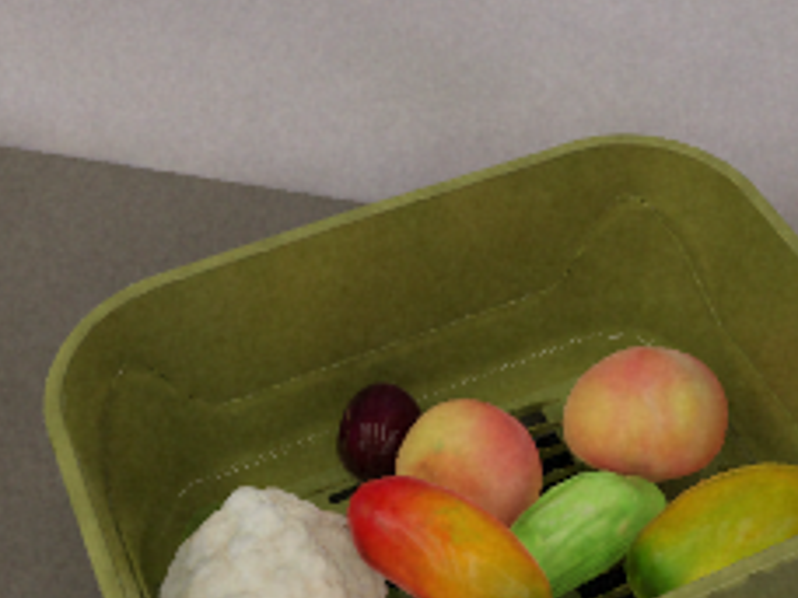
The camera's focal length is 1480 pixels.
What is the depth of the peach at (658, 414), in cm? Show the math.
True span ≈ 8.9 cm
Edge pixels: (564, 414), (727, 414)
Span in pixels = 727 − 564 = 163 px
Distance = focal length × true span / span in pixels = 1480 × 8.9 / 163 = 80.8 cm
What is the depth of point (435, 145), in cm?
98.1
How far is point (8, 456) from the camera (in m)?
0.883
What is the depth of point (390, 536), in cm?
70.5
